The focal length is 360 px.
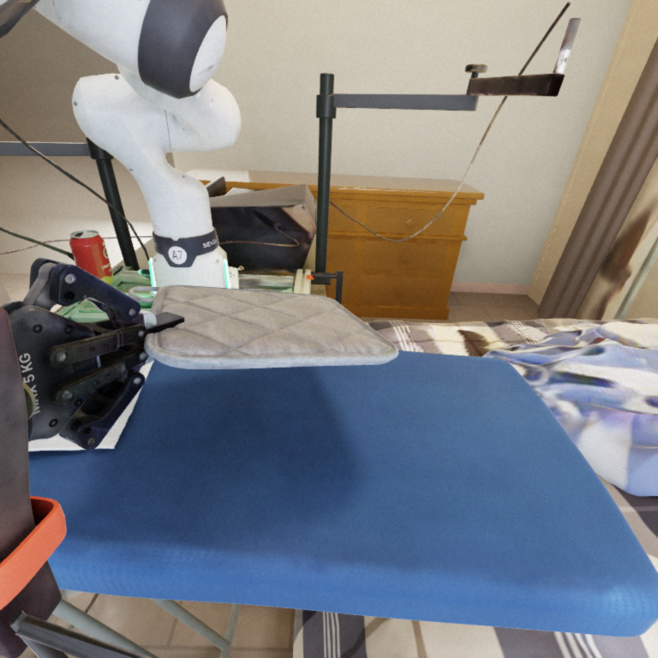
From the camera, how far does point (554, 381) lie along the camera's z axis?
683mm

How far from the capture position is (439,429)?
15.95 inches

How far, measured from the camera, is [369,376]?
1.602 feet

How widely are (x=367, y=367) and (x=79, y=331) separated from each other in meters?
0.362

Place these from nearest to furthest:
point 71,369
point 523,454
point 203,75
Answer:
point 71,369, point 203,75, point 523,454

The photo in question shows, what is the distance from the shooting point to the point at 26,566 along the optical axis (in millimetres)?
126

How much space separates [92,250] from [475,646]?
2.999ft

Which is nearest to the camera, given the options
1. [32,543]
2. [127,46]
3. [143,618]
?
[32,543]

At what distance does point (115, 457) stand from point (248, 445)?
127 mm

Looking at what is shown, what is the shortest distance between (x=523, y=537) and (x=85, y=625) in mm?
783

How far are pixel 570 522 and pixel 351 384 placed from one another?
260mm

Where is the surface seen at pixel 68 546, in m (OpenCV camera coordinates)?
(-0.201, 0.168, 0.274)

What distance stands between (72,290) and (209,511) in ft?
0.686

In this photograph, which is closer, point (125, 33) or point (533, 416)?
point (125, 33)

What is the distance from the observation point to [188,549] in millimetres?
276

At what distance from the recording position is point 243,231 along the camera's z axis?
0.954 meters

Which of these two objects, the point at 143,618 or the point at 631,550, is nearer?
the point at 631,550

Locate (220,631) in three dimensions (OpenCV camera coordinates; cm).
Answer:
(-29.1, 81.4, 95.4)

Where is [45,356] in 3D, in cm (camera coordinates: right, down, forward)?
(-15.9, 1.6, 19.9)

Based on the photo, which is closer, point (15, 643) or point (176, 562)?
point (15, 643)

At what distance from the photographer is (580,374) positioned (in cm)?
69.0

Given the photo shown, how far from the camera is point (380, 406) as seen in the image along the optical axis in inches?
17.11

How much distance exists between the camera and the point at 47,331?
0.653 ft
